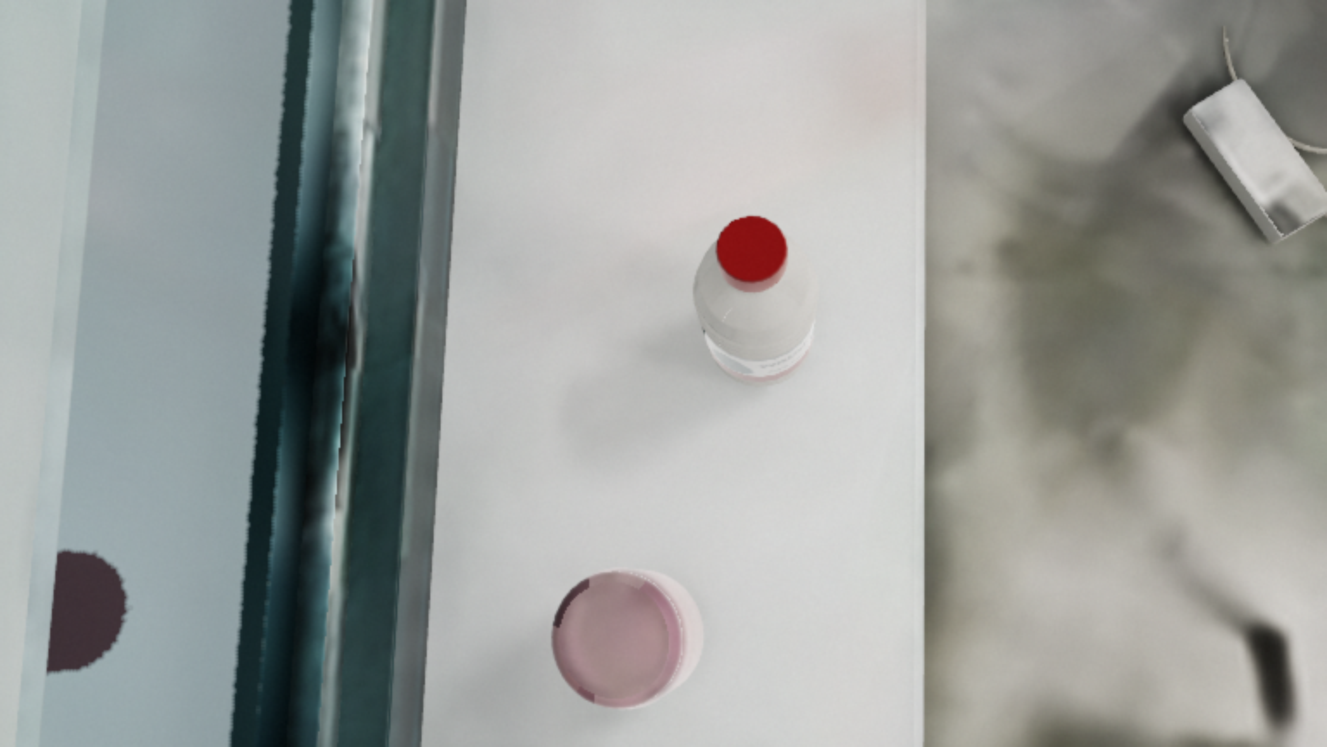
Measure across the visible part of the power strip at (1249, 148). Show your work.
Real span ≈ 13.9 cm
Edge pixels: (1211, 96), (1305, 226)
Span in pixels = √((1305 − 1211)² + (226 − 96)²) = 160 px
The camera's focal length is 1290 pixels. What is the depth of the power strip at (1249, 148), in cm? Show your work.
Distance from the camera = focal length × real span / span in pixels = 1290 × 13.9 / 160 = 112.1 cm
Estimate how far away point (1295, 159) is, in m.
1.128
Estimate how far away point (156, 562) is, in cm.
54.4
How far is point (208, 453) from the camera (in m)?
0.591
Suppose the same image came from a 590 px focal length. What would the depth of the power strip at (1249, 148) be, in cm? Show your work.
Distance from the camera = focal length × real span / span in pixels = 590 × 13.9 / 160 = 51.3 cm
